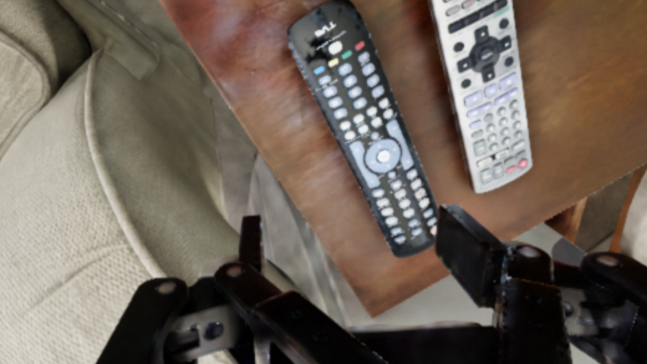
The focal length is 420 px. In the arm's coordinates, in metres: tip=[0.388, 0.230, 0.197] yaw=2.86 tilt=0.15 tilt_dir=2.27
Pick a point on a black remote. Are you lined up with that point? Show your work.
Black remote: at (377, 119)
Going straight down, the gripper lands at: (278, 118)
Error right in the picture ≈ 0.062 m
Error up in the picture ≈ 0.004 m
Picture right, in the arm's axes = (cos(yaw), sin(yaw)) = (cos(2.86), sin(2.86)) = (-0.961, 0.278)
Picture up, in the arm's axes = (-sin(yaw), cos(yaw)) = (-0.278, -0.961)
Move = error right × picture right + error up × picture up = 0.062 × (-0.961, 0.278) + 0.004 × (-0.278, -0.961) = (-0.061, 0.013) m
Target = tip + move = (0.388, 0.230) + (-0.061, 0.013) = (0.327, 0.243) m
Length of the move = √((-0.061)² + 0.013²) = 0.062 m
Lined up (within 0.02 m)? 0.062 ≥ 0.02, so no
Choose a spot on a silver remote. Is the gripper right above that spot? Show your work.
Silver remote: at (469, 1)
Going straight down, the gripper lands at: (278, 118)
Error right in the picture ≈ 0.120 m
Error up in the picture ≈ 0.073 m
Picture right, in the arm's axes = (cos(yaw), sin(yaw)) = (cos(2.86), sin(2.86)) = (-0.961, 0.278)
Picture up, in the arm's axes = (-sin(yaw), cos(yaw)) = (-0.278, -0.961)
Move = error right × picture right + error up × picture up = 0.120 × (-0.961, 0.278) + 0.073 × (-0.278, -0.961) = (-0.136, -0.037) m
Target = tip + move = (0.388, 0.230) + (-0.136, -0.037) = (0.252, 0.193) m
Length of the move = √((-0.136)² + (-0.037)²) = 0.141 m
Lined up (within 0.02 m)? 0.141 ≥ 0.02, so no
